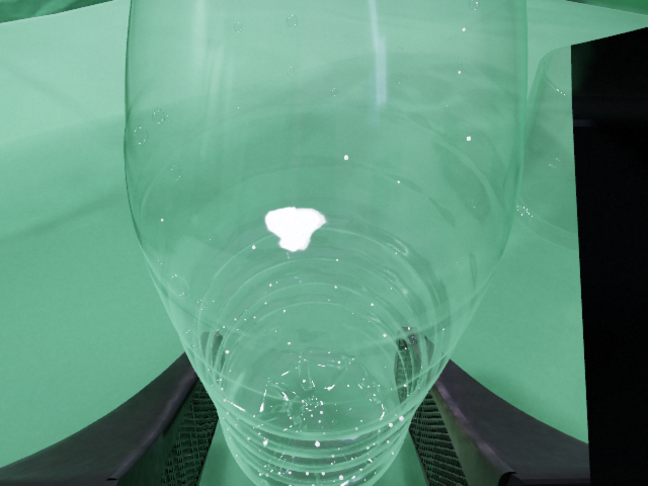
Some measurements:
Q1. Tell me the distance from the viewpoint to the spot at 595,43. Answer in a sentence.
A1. I'd say 1.4 cm.

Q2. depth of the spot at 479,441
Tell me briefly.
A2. Around 7.8 cm.

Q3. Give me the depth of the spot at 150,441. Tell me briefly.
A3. About 7.7 cm from the camera.

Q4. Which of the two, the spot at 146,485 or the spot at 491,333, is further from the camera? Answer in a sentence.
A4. The spot at 491,333 is further away.

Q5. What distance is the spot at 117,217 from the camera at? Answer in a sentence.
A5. Its depth is about 21.9 cm.

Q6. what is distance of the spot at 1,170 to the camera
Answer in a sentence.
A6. The depth is 24.6 cm.

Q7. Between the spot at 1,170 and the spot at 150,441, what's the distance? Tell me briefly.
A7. Somewhere around 25.0 cm.

